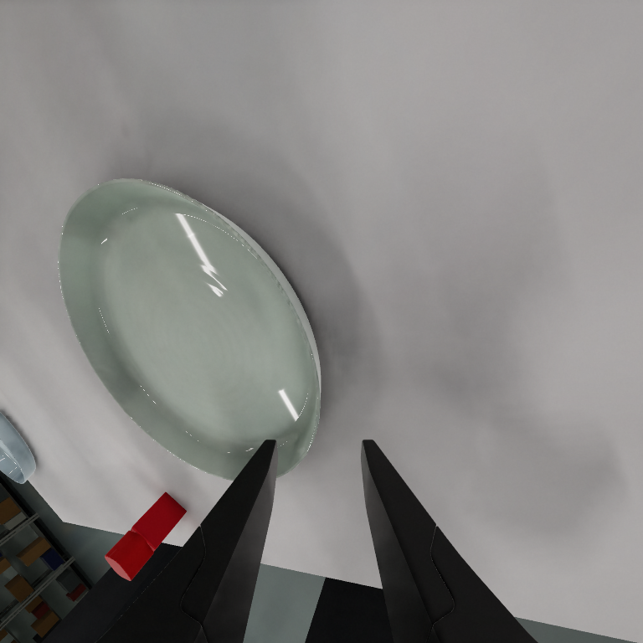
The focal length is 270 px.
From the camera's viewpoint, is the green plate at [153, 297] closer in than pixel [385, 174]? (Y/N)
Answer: N
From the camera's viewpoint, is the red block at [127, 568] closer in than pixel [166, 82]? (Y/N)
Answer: N
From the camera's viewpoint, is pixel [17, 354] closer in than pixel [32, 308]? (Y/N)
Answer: N
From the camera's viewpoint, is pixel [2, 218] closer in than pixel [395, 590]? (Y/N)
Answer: N
